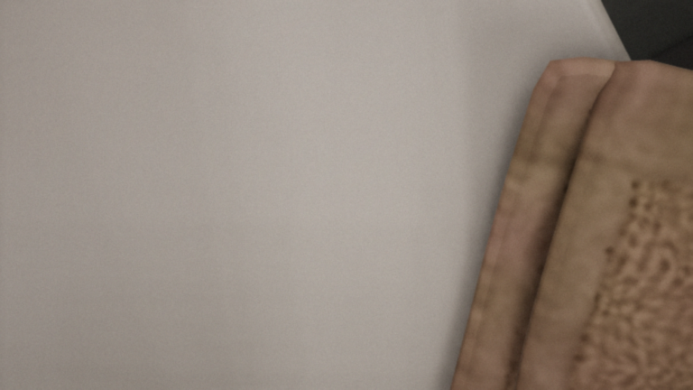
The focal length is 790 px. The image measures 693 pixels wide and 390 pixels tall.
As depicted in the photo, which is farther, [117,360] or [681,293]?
[117,360]

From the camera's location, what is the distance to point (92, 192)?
0.126m

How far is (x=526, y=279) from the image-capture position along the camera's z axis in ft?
0.371

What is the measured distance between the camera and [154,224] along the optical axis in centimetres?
12.5

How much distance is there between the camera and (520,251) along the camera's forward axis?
11.2 cm

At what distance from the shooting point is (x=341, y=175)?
12.0 centimetres

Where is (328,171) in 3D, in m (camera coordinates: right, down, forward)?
(-0.003, -0.004, 0.120)

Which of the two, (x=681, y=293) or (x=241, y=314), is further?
(x=241, y=314)

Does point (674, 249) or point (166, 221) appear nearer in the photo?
point (674, 249)

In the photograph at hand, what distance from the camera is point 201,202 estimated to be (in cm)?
12.3

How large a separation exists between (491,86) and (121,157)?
0.191 ft

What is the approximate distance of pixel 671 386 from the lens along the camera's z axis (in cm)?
10.7

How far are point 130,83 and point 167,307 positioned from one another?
3.6cm

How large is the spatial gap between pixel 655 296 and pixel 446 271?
0.030 metres

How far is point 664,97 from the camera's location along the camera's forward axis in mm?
99

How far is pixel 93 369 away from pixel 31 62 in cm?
5.1

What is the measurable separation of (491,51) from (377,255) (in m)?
0.035

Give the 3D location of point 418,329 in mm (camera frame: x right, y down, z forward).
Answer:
(11, 21, 121)

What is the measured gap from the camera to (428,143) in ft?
0.384

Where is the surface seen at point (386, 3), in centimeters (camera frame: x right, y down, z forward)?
(0.6, -2.8, 11.5)
